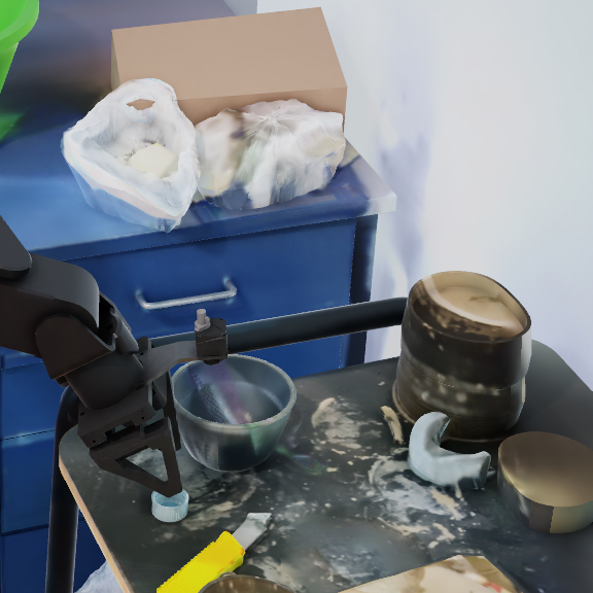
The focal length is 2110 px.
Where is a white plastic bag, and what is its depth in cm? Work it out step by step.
Position in the image: (99, 163)
Edges: (82, 192), (195, 130)
Size in pixels = √((195 - 82)² + (192 - 130)²) = 129 px
Physical size ≈ 14.2 cm
Depth = focal length × physical size / size in pixels = 2110 × 14.2 / 129 = 232.3 cm
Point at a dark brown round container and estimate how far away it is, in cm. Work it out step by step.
Position in the image: (478, 387)
Edges: (455, 434), (473, 272)
Size in pixels = √((473 - 455)² + (434 - 272)²) = 163 px
Physical size ≈ 15.5 cm
Depth = focal length × physical size / size in pixels = 2110 × 15.5 / 163 = 200.6 cm
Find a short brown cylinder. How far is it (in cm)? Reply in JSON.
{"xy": [533, 481], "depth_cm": 178.6}
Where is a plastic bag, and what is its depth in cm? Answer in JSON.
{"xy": [254, 161], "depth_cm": 222.9}
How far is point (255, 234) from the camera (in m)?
2.251
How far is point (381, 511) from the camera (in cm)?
179.2
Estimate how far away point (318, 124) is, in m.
2.283
